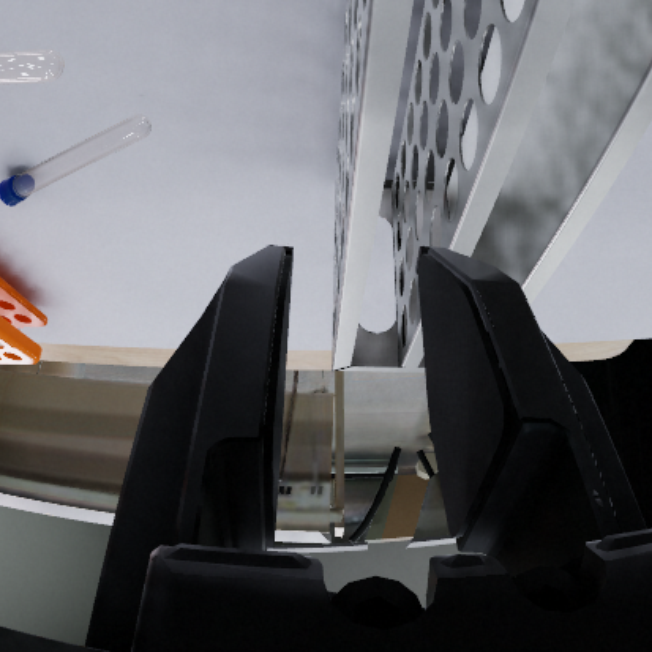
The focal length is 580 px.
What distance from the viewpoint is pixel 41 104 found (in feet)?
0.79

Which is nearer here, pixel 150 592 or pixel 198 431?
pixel 150 592

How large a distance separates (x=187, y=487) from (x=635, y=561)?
38mm

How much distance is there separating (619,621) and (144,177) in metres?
0.30

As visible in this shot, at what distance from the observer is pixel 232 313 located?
71mm

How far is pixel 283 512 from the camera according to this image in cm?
152.0

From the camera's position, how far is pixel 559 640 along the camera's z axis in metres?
0.03

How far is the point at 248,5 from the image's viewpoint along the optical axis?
0.19 m

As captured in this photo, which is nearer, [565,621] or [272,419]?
[565,621]

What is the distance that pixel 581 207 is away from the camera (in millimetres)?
139

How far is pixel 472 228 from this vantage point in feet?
0.49

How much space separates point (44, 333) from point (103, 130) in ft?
0.96

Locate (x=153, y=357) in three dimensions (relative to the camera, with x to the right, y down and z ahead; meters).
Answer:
(-0.176, 0.035, 0.580)

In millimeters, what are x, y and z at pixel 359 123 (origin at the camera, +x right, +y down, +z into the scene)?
(7, -42, 115)

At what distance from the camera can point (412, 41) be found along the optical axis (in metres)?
0.21

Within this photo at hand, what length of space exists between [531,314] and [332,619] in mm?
54

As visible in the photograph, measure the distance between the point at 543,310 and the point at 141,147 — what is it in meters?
0.31

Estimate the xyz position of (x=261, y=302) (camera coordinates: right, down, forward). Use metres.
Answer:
(-0.008, -0.003, 0.073)

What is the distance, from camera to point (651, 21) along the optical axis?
0.09 meters

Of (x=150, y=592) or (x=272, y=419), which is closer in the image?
(x=150, y=592)
